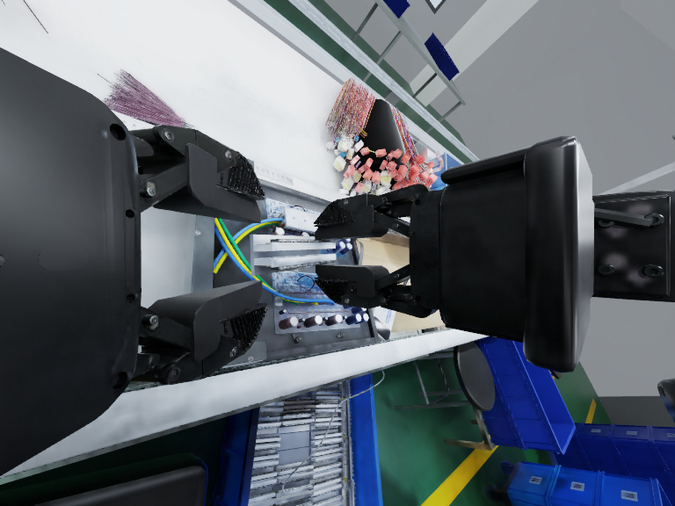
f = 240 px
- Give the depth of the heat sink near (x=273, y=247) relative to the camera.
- 21.4 centimeters
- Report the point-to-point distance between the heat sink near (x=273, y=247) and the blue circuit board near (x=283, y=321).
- 15.4 centimeters
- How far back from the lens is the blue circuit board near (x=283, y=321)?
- 33.0 centimeters
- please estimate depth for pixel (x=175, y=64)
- 40.7 centimeters
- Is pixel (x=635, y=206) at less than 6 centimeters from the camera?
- Nope
